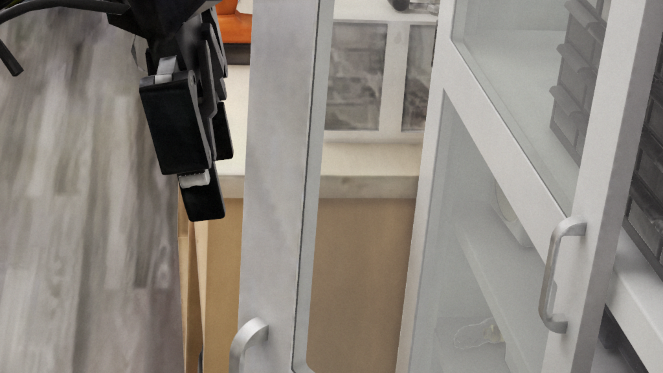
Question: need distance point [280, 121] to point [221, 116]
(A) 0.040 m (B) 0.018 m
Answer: A

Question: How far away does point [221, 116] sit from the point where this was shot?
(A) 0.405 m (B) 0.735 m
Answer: B

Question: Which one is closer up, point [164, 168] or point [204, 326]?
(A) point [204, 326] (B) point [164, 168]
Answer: B

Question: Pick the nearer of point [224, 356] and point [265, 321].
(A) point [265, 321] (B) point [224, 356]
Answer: A

